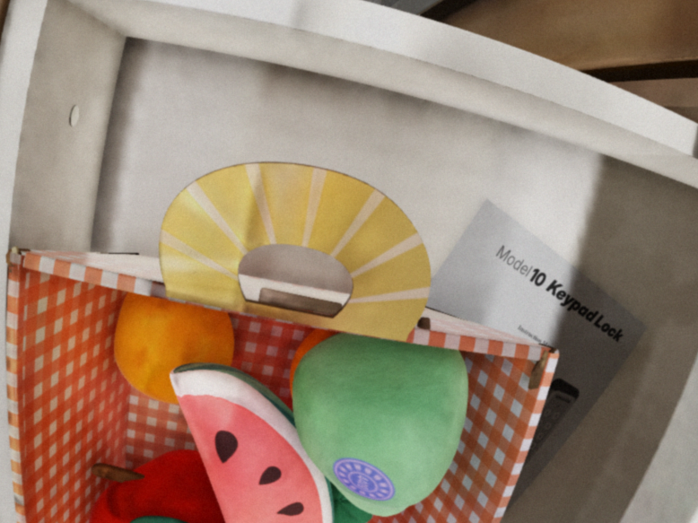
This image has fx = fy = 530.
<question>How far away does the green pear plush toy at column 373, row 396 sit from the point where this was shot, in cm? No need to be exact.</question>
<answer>The z-distance from the camera to the green pear plush toy at column 373, row 396 is 17 cm.</answer>
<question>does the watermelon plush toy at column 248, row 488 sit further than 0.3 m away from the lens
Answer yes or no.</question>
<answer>No.</answer>
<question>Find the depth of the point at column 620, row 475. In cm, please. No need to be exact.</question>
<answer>From the viewpoint of this photo, the point at column 620, row 475 is 33 cm away.</answer>
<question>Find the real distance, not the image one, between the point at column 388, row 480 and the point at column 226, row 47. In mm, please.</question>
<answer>Measured point to point, the point at column 388, row 480 and the point at column 226, row 47 are 175 mm apart.</answer>
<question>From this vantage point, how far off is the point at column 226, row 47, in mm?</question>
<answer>Along the camera's viewing axis, the point at column 226, row 47 is 201 mm out.</answer>
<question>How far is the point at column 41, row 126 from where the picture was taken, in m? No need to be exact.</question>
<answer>The camera is separated from the point at column 41, row 126 by 0.14 m.</answer>
